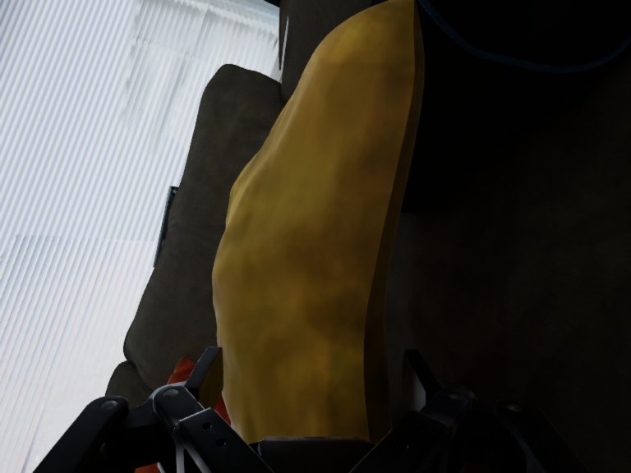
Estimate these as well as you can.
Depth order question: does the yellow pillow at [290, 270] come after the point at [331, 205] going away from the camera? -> Yes
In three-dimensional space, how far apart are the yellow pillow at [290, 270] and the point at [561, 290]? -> Approx. 15.0 cm
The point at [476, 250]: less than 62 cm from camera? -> Yes
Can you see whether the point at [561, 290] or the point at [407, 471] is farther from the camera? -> The point at [561, 290]
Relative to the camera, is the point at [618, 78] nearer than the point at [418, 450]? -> No
